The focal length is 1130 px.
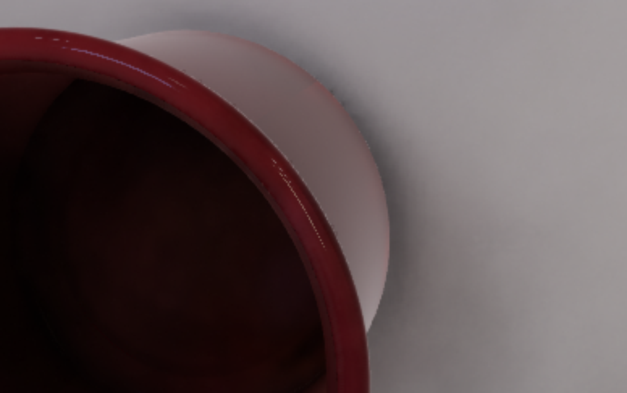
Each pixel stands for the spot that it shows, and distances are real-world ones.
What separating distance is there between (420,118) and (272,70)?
0.038 m

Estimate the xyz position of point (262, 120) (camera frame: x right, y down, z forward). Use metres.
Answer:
(-0.008, -0.012, 0.179)

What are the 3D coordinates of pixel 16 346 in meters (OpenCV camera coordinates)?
(-0.065, 0.033, 0.246)

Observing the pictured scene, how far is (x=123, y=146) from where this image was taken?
247 mm

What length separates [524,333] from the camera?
0.243 m

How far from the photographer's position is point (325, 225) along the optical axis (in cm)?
15.3

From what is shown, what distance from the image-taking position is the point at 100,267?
0.834 ft

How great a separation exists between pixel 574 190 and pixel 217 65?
8.4 cm

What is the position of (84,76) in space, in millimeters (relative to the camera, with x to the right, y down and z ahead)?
(-32, -17, 157)

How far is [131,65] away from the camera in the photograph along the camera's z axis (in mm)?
152

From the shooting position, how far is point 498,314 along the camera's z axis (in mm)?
243

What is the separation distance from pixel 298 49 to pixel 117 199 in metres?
0.053

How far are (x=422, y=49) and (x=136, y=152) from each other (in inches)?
2.61

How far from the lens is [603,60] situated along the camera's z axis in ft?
0.749

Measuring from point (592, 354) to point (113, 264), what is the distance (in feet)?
0.350

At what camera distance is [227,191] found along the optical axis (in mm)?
245

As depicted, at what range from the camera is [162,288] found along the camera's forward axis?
0.829 ft

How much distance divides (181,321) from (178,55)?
81 millimetres
